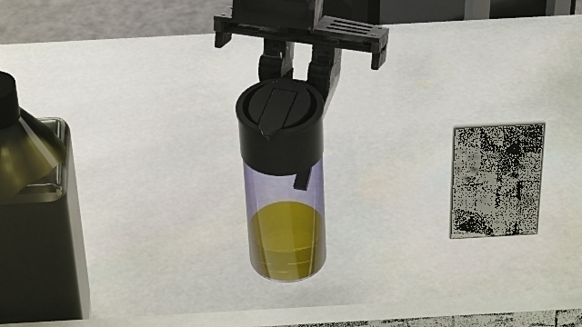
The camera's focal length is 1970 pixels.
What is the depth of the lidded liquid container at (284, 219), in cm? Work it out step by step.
Real size ≈ 6.8 cm
Opposite edges: (247, 222), (324, 217)
Apparent size = √((324 − 247)² + (222 − 217)²) = 77 px
Distance = focal length × real size ÷ apparent size = 1970 × 6.8 ÷ 77 = 174.0 cm
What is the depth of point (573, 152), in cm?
194.8
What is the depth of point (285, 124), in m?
1.635
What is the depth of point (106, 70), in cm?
207.1
